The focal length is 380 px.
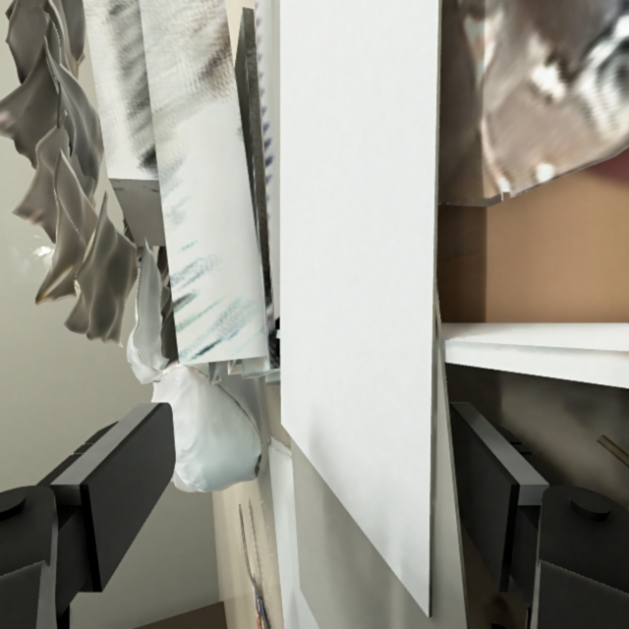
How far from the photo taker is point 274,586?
1.543 ft

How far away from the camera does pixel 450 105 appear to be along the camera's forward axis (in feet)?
0.340

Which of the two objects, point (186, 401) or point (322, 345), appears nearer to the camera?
point (322, 345)

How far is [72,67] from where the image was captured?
1.041ft

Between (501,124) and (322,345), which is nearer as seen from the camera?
(501,124)

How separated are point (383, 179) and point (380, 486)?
0.079 metres

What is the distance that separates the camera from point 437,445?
0.078m

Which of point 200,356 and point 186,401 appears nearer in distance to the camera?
point 200,356

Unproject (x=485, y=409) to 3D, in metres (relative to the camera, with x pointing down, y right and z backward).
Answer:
(0.028, 0.051, -0.112)

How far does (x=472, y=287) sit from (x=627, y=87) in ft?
0.172

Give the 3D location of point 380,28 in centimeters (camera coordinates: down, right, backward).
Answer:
(-7.2, 1.7, -9.5)

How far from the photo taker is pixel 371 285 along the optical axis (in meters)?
0.101

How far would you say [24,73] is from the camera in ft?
0.804

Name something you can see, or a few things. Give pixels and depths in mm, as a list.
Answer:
- white card (340,93): 119 mm

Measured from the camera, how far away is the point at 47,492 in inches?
2.39

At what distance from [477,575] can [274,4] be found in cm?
28.2

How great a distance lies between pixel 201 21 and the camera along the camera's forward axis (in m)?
0.241

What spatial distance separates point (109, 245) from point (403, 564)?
25.3cm
